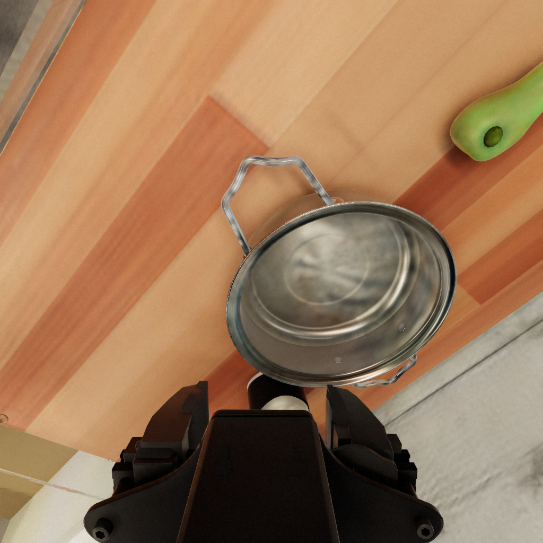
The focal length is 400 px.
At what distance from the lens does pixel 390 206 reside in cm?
14.5

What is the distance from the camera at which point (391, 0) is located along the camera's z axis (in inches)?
5.34

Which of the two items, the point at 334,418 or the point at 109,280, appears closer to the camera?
the point at 334,418

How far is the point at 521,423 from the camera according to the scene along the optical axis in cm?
19.2

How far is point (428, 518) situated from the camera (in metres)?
0.112

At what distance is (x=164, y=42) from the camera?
0.443 feet

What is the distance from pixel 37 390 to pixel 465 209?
23.8 cm

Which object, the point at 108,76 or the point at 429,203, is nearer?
the point at 108,76

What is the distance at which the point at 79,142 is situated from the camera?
0.149 m

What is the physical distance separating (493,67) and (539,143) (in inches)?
1.66

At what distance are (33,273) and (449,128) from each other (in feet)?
0.617

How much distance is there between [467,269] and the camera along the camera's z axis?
0.670 feet

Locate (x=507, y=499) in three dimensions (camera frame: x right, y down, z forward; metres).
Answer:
(0.106, 0.103, 0.180)

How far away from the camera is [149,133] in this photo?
15.0cm

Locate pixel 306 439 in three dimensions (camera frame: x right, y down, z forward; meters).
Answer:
(0.008, 0.040, 0.095)

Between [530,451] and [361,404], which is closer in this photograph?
[361,404]

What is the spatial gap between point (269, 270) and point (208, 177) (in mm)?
53
